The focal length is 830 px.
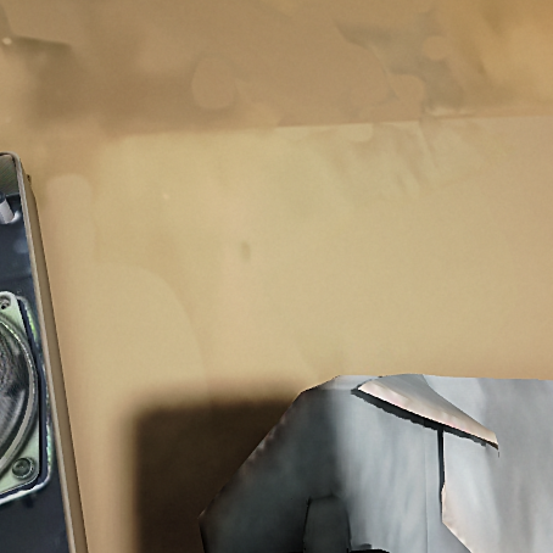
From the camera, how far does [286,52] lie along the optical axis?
31.7 cm

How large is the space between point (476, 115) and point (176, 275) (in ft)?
0.412

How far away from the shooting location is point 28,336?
249 millimetres

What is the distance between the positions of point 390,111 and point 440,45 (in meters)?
0.041

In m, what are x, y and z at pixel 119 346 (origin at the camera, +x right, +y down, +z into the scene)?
(-0.047, 0.021, 0.250)

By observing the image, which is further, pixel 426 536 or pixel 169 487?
pixel 169 487

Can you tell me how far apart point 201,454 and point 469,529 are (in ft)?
0.247

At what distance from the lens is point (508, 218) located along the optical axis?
0.906 feet

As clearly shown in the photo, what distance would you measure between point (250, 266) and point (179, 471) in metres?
0.070

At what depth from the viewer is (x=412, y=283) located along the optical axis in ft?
0.862

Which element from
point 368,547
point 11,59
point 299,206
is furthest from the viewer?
point 11,59

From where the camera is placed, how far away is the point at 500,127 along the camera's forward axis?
29.7cm

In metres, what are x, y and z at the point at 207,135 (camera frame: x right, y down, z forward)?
(-0.024, -0.050, 0.294)

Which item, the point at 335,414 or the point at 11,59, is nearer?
the point at 335,414

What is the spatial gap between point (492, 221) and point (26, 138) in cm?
16.4

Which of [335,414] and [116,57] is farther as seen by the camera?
[116,57]

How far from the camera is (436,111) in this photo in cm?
30.1

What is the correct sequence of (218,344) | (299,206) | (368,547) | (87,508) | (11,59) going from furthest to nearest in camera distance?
(11,59)
(299,206)
(218,344)
(87,508)
(368,547)

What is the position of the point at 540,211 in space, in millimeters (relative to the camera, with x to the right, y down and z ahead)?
(89, -22, 278)

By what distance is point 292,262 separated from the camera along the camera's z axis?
10.49 inches

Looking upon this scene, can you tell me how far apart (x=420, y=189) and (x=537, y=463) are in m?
0.110

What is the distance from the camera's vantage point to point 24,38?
320 mm

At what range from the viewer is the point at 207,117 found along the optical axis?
0.981ft
